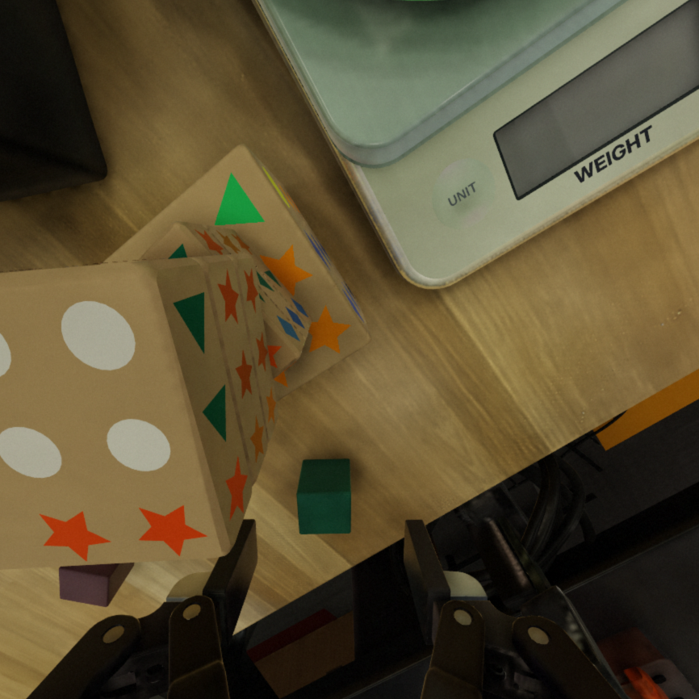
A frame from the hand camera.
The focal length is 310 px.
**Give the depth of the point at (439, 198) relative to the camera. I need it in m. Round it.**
~0.11 m

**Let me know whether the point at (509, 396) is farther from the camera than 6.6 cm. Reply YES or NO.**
YES

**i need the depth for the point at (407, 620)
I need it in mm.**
~229 mm

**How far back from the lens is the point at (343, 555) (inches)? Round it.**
~7 in

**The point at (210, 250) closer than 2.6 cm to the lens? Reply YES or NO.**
NO

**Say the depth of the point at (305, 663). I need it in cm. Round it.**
~119 cm

